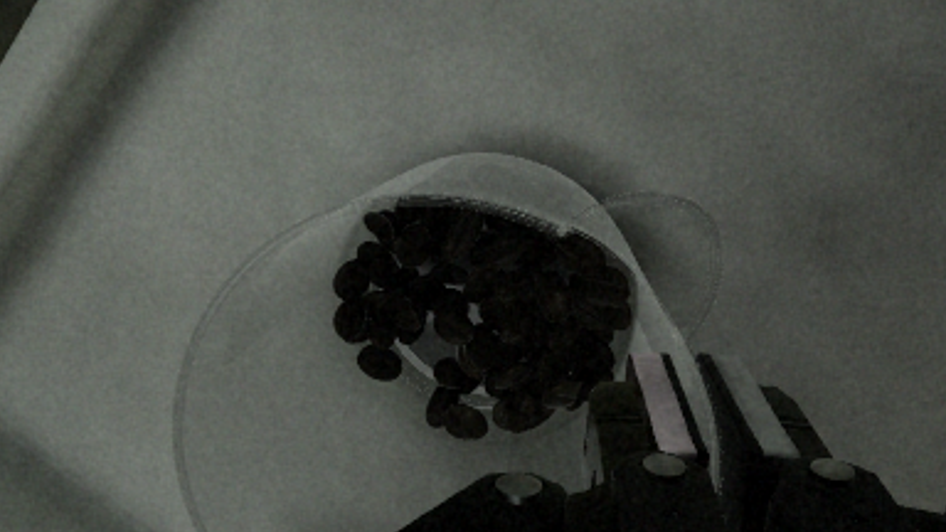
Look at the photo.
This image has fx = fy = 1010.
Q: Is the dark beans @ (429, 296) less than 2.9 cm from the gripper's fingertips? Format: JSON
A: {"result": false}
